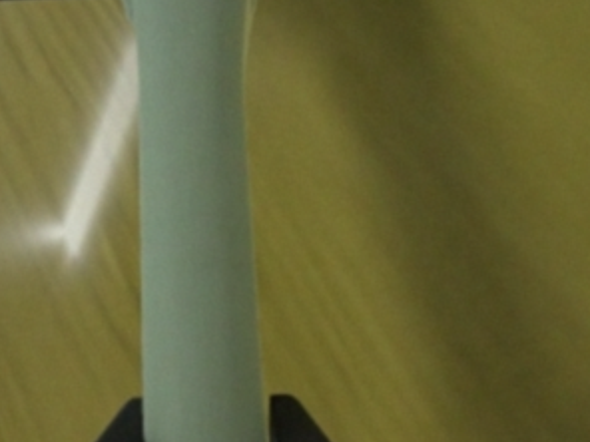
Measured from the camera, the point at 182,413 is 96 mm away.
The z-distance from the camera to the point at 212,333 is 99 mm.
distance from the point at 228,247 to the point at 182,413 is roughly 19 mm
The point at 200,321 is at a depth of 99 mm.
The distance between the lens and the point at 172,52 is 110 mm.
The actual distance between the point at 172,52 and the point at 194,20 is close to 5 mm.
